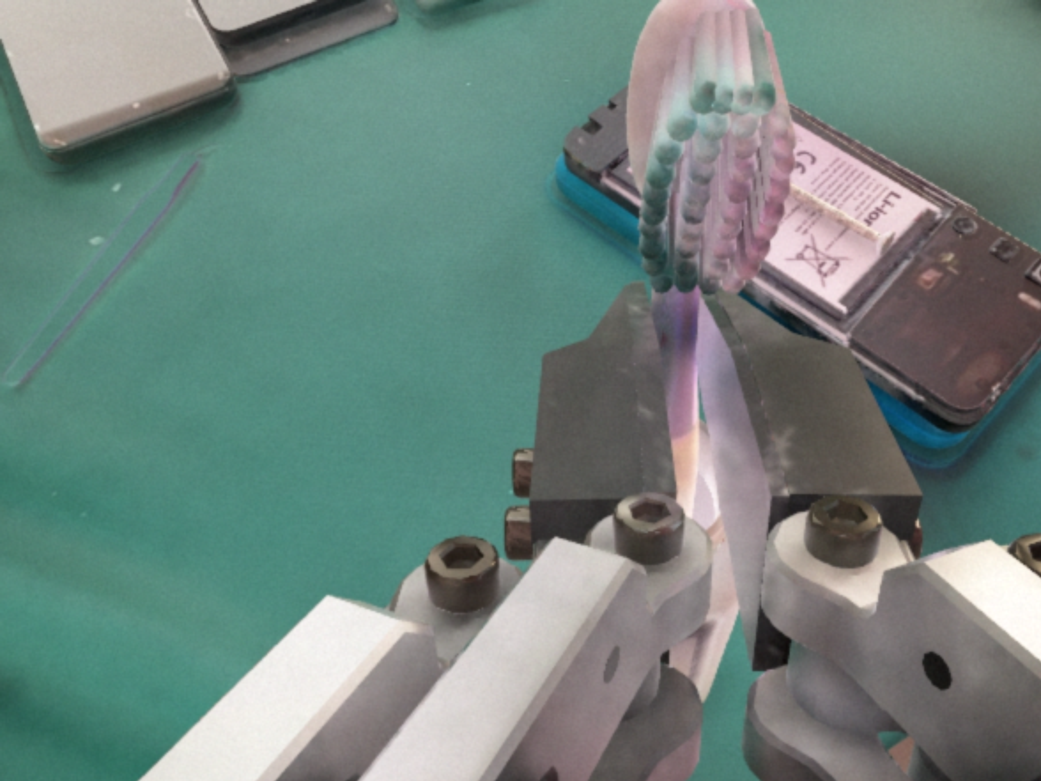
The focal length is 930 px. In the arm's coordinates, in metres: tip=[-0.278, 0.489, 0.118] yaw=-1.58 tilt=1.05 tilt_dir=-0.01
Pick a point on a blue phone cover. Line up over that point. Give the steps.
Blue phone cover: pixel (593, 206)
Spot straight below the gripper: (631, 605)
Gap right in the image ≈ -0.009 m
Gap up in the image ≈ 0.144 m
Image right, in the arm's axes = (cos(yaw), sin(yaw)) = (cos(-1.58), sin(-1.58)) = (-0.009, -1.000)
Image up, in the arm's axes = (-sin(yaw), cos(yaw)) = (1.000, -0.009)
Move = gap right * image right + gap up * image up = -0.009 * (-0.009, -1.000) + 0.144 * (1.000, -0.009) = (0.144, 0.008) m
Goal = tip + move = (-0.278, 0.489) + (0.144, 0.008) = (-0.134, 0.497) m
Distance to move = sqrt(0.144^2 + 0.008^2) = 0.144 m
Lined up already (within 0.02 m)? 0.144 >= 0.02, so no
